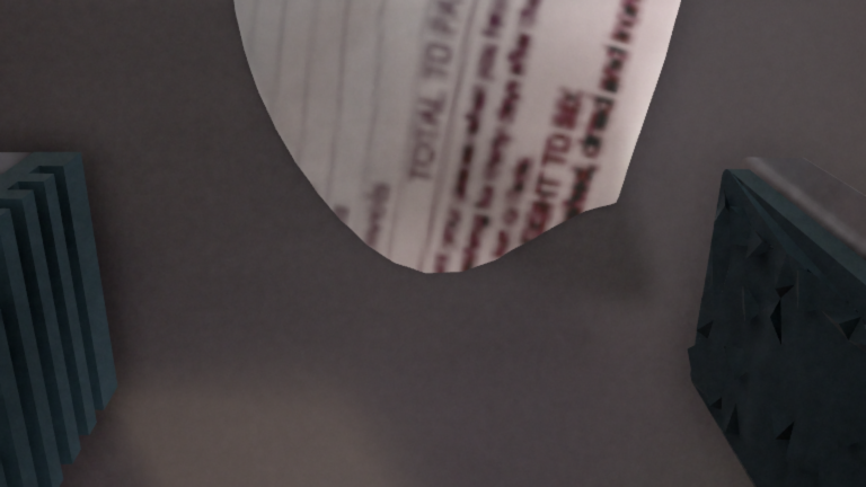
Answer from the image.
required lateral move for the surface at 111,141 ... Left
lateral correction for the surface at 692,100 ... Right by 36 millimeters
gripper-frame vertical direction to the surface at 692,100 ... Up
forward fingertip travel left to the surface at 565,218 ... 16 millimeters
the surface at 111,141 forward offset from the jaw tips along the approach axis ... 14 millimeters
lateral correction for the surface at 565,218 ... Right by 19 millimeters
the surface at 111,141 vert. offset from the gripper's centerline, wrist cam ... Up by 10 millimeters
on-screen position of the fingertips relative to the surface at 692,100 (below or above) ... Below
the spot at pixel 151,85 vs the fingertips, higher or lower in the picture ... Higher
